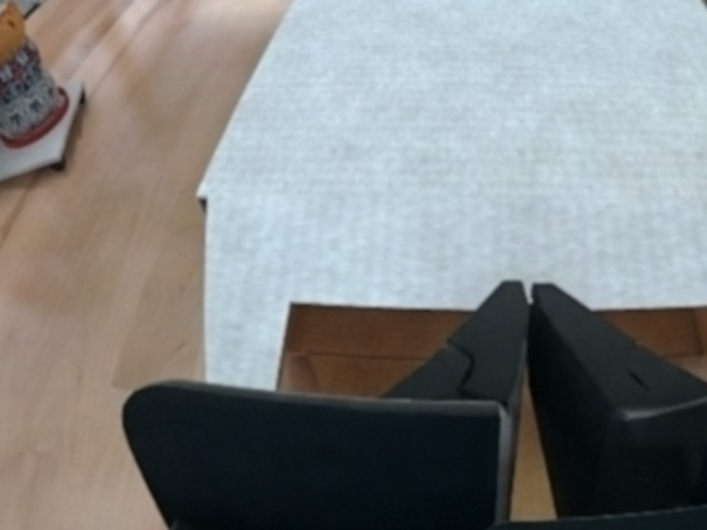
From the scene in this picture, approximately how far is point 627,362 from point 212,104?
0.383 metres

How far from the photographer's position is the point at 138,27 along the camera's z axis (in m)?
0.494

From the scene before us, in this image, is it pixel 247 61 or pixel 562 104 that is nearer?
pixel 562 104

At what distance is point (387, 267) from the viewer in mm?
152

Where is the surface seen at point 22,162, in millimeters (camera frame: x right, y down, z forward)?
(-257, -66, 367)

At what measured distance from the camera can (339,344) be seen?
26.2cm

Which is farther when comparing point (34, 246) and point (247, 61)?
point (247, 61)

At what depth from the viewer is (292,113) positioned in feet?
0.621

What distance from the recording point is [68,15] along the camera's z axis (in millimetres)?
553

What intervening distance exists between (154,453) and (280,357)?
0.109 meters

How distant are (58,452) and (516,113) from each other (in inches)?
10.74

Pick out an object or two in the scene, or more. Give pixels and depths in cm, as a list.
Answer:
- patterned candle [15,86]: 34.6 cm
- pedestal [43,149]: 37.0 cm

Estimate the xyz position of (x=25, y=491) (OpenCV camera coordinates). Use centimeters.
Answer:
(-17.6, 12.3, 24.3)

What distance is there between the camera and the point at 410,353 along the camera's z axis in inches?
9.97

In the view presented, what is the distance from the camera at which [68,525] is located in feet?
0.758

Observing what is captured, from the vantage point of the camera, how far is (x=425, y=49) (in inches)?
7.93

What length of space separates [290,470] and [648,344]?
24.0 cm

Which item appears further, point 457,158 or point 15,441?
point 15,441
